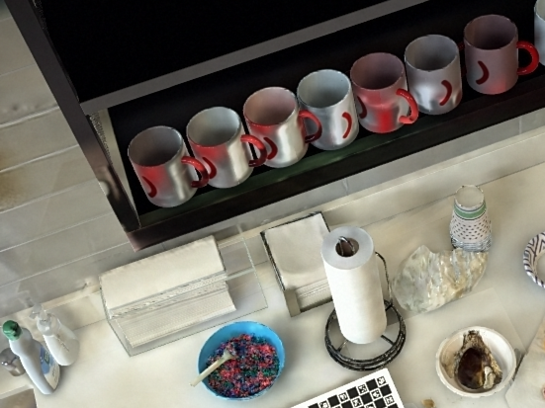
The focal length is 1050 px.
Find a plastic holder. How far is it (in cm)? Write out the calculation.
Pixel: (216, 295)
Edge pixels: (108, 323), (256, 272)
Size in the image = √((256 - 108)² + (323 - 272)²) = 157 px
Actual size ≈ 30.6 cm
Distance from the camera = focal length × actual size / size in the image = 1050 × 30.6 / 157 = 204.6 cm
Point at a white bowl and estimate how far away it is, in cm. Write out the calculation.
Pixel: (447, 372)
Edge pixels: (435, 362), (516, 362)
Size in the image = 516 - 435 = 81 px
Actual size ≈ 15.7 cm
Distance from the camera = focal length × actual size / size in the image = 1050 × 15.7 / 81 = 203.5 cm
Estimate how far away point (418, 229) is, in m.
2.30
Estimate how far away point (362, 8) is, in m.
1.37
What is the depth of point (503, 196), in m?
2.33
